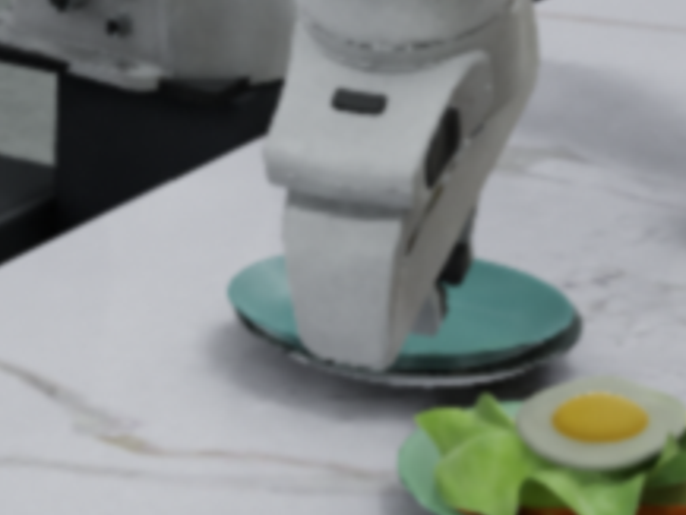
Judge whether the green lettuce at [485, 443] lies more than 220cm away from the camera.
=> no
How far back from the lens is the spot at [406, 358] (centimeters)? Just the number.
=> 150
Give the depth of the spot at [343, 345] relative to the camera. I need it in centimeters. Just the number.
=> 120
How far off is the spot at [637, 99] from whoever took this picture (centimeters)? Just the number.
=> 206
How far is the spot at [637, 99] to the green lettuce at [485, 443] (centimeters)? Just the number.
=> 74
